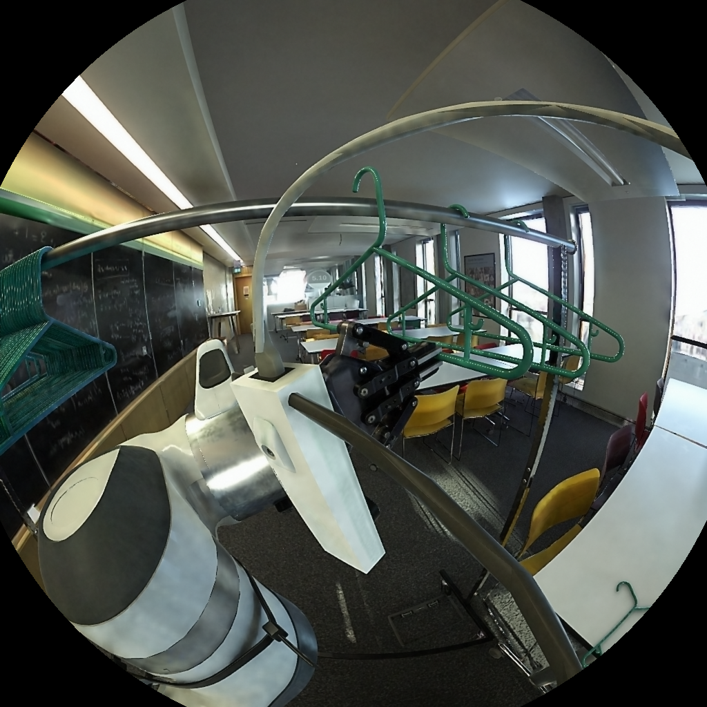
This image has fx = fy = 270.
Question: At what distance from the camera does the yellow chair at [583, 494] appear?
Answer: Approx. 76.3 cm

Question: Distance from the yellow chair at [583, 494] to the green hanger at [527, 340]?
Answer: Approx. 124.5 cm

Question: depth from camera for the spot at pixel [306, 649]
Answer: Approx. 8.8 cm

Question: How far does the camera sit from the green hanger at [527, 340]?
Answer: Approx. 16.5 cm

